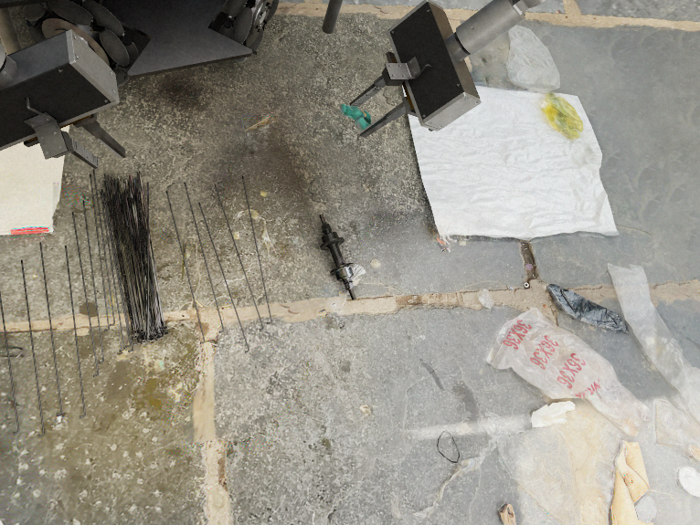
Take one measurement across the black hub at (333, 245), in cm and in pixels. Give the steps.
True size: about 15.4 cm
Edge pixels: (321, 214), (354, 300)
Size in the image = sqrt((354 - 321)^2 + (300 - 214)^2) = 92 px
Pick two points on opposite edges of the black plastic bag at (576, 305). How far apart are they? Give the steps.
True size: about 16.3 cm
Edge pixels: (548, 292), (628, 331)
Size in the image = sqrt((628 - 548)^2 + (331 - 292)^2) = 89 px
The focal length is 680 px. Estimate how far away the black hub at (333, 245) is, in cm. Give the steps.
Distance = focal length * true size / size in the image = 680 * 15.4 / 92 = 113.8 cm
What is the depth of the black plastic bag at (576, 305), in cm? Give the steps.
Distance = focal length * true size / size in the image = 680 * 16.3 / 89 = 124.5 cm
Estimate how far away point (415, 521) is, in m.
1.00
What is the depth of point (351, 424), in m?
1.03
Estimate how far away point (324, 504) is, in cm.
97.8
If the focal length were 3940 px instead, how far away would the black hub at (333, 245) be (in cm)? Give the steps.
Distance = focal length * true size / size in the image = 3940 * 15.4 / 92 = 659.5 cm
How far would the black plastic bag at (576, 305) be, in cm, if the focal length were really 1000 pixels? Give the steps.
Distance = focal length * true size / size in the image = 1000 * 16.3 / 89 = 183.1 cm
